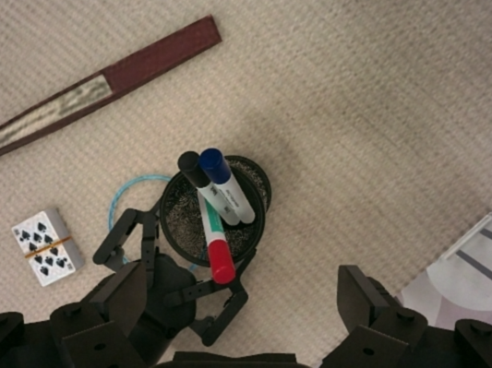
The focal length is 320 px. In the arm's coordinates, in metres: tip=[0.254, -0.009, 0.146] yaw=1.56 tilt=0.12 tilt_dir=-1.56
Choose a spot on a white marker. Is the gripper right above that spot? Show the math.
White marker: at (208, 216)
Going straight down, the gripper lands at: (262, 218)
Error right in the image ≈ -0.054 m
Error up in the image ≈ -0.009 m
Image right, in the arm's axes = (cos(yaw), sin(yaw)) = (cos(1.56), sin(1.56)) = (0.011, 1.000)
Image up, in the arm's axes = (-sin(yaw), cos(yaw)) = (-1.000, 0.011)
Move = error right × image right + error up × image up = -0.054 × (0.011, 1.000) + (-0.009) × (-1.000, 0.011) = (0.008, -0.054) m
Target = tip + move = (0.254, -0.009) + (0.008, -0.054) = (0.262, -0.063) m
Length of the move = √(0.008² + (-0.054)²) = 0.055 m
Lined up (within 0.02 m)? 0.055 ≥ 0.02, so no
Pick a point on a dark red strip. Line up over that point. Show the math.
Dark red strip: at (145, 61)
Going straight down, the gripper lands at: (262, 218)
Error right in the image ≈ -0.140 m
Error up in the image ≈ 0.145 m
Image right, in the arm's axes = (cos(yaw), sin(yaw)) = (cos(1.56), sin(1.56)) = (0.011, 1.000)
Image up, in the arm's axes = (-sin(yaw), cos(yaw)) = (-1.000, 0.011)
Move = error right × image right + error up × image up = -0.140 × (0.011, 1.000) + 0.145 × (-1.000, 0.011) = (-0.147, -0.138) m
Target = tip + move = (0.254, -0.009) + (-0.147, -0.138) = (0.107, -0.147) m
Length of the move = √((-0.147)² + (-0.138)²) = 0.202 m
Lined up before moving (within 0.02 m)? 0.202 ≥ 0.02, so no
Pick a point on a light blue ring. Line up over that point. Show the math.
Light blue ring: at (124, 188)
Going straight down, the gripper lands at: (262, 218)
Error right in the image ≈ -0.175 m
Error up in the image ≈ 0.001 m
Image right, in the arm's axes = (cos(yaw), sin(yaw)) = (cos(1.56), sin(1.56)) = (0.011, 1.000)
Image up, in the arm's axes = (-sin(yaw), cos(yaw)) = (-1.000, 0.011)
Move = error right × image right + error up × image up = -0.175 × (0.011, 1.000) + 0.001 × (-1.000, 0.011) = (-0.003, -0.175) m
Target = tip + move = (0.254, -0.009) + (-0.003, -0.175) = (0.251, -0.184) m
Length of the move = √((-0.003)² + (-0.175)²) = 0.175 m
Lined up before moving (within 0.02 m)? 0.175 ≥ 0.02, so no
